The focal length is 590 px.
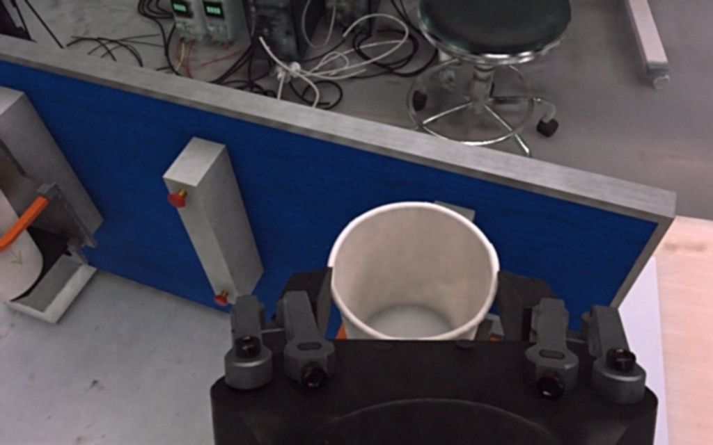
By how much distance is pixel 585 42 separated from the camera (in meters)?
1.835

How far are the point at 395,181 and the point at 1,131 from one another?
25.8 cm

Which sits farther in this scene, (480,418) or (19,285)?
(19,285)

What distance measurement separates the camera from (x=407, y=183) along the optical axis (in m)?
0.313

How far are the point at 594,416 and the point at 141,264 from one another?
0.488 m

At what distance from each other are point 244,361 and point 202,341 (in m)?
0.456

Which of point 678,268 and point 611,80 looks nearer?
point 678,268

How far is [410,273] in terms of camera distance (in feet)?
0.909

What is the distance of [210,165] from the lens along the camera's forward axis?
1.109 ft

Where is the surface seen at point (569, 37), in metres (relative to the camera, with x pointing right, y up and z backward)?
(0.669, 0.584, -1.856)

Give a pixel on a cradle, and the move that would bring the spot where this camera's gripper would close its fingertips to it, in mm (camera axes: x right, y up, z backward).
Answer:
(53, 231), offset (-254, 13, -211)

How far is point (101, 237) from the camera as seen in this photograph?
0.523 meters

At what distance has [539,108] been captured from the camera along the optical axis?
5.442ft

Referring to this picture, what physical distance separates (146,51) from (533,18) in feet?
4.116

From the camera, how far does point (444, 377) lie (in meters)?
0.128

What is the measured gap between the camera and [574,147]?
1.561 m

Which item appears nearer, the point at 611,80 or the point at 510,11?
the point at 510,11

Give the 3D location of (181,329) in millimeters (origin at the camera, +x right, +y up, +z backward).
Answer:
(-167, -102, -561)
